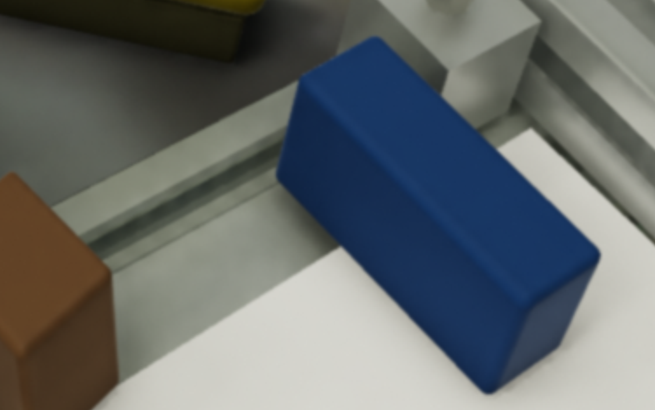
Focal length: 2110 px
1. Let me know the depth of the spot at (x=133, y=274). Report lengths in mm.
roughly 386 mm
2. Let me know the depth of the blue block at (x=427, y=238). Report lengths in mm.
roughly 366 mm
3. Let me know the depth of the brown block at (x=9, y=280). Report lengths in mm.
roughly 340 mm
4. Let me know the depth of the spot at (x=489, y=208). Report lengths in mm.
roughly 363 mm
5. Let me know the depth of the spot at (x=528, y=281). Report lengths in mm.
roughly 355 mm
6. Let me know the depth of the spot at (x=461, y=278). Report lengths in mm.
roughly 363 mm
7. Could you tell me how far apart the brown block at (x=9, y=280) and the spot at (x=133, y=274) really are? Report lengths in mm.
roughly 49 mm
